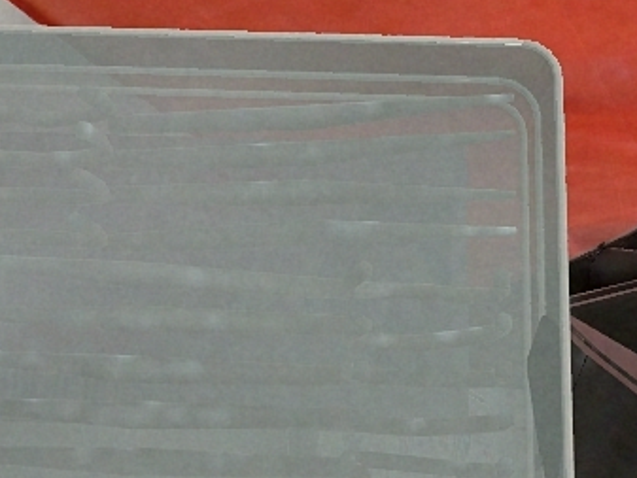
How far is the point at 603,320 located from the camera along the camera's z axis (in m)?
0.22

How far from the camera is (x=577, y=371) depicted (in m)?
0.13

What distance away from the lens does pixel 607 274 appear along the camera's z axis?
0.28 m

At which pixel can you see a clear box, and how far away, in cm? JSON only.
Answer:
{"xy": [261, 191], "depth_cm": 13.7}

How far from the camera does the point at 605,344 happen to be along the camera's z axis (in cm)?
13.3

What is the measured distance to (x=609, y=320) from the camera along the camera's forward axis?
22.4 centimetres

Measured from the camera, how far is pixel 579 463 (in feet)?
0.44

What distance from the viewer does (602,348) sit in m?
0.13
